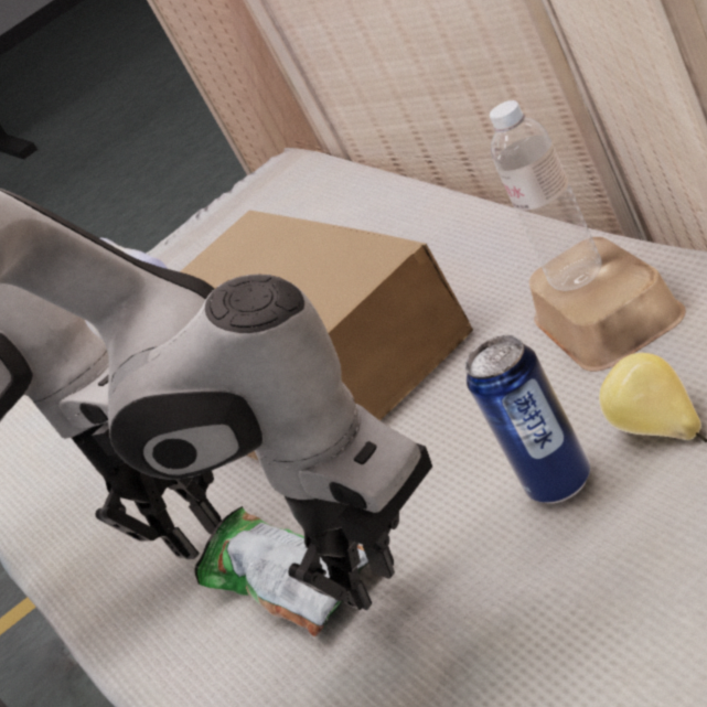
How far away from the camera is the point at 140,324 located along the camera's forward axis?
105.9 cm

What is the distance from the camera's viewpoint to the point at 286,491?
1.080 m

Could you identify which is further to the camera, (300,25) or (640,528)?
(300,25)

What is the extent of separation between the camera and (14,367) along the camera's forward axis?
125.6cm

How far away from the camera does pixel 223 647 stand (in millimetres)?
1279

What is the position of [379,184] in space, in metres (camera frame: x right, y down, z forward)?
(0.037, -0.238, 1.917)

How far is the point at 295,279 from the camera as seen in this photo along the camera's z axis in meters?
1.523

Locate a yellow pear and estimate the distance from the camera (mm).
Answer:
(663, 404), 1189 mm

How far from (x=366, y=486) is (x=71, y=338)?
385mm

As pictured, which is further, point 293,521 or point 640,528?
point 293,521

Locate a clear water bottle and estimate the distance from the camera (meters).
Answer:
[563, 263], 1.361 meters

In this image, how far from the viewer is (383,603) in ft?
4.009

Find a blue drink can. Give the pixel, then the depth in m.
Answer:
(558, 474), 1.190 m

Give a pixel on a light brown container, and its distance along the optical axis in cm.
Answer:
(622,286), 134.8 cm

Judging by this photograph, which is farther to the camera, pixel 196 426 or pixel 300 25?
pixel 300 25

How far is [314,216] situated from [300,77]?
9.23 inches

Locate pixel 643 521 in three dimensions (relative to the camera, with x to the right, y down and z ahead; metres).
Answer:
(0.247, 0.143, 1.148)

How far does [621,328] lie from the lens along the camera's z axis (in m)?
1.330

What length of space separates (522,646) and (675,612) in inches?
5.10

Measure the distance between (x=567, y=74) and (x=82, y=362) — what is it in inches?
31.17

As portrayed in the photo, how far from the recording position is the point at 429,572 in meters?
1.225
